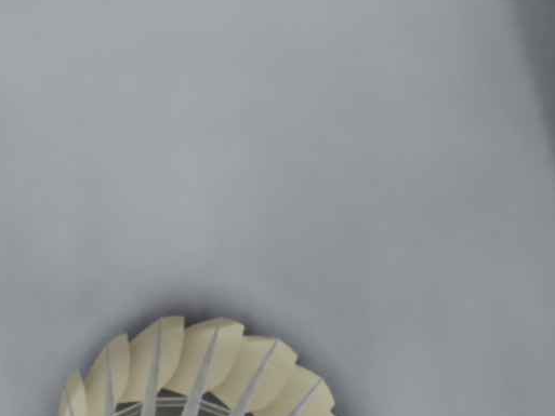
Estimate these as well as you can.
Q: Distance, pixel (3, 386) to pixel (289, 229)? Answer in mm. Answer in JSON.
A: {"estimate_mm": 74}
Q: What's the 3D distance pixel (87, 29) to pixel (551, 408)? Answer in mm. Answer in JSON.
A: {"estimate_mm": 139}
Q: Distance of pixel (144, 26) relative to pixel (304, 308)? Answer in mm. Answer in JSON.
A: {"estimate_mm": 78}
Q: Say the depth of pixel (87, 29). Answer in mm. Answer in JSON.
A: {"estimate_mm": 196}
